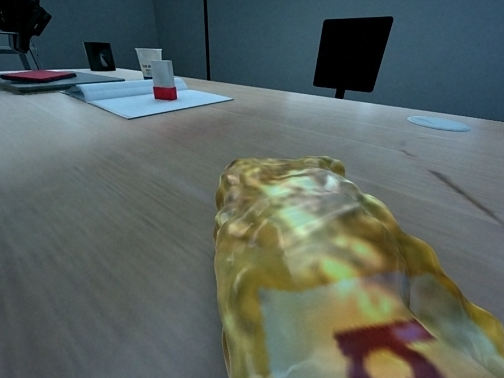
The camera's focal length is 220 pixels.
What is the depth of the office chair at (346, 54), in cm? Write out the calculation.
Physical size ~ 42.2 cm
Edges: (318, 50), (381, 60)
Size in the image = sqrt((381 - 318)**2 + (60 - 50)**2) = 64 px
Depth = focal length * physical size / size in the image = 220 * 42.2 / 64 = 145.1 cm
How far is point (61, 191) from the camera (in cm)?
14.9
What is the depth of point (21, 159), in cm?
18.7
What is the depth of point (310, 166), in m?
0.093
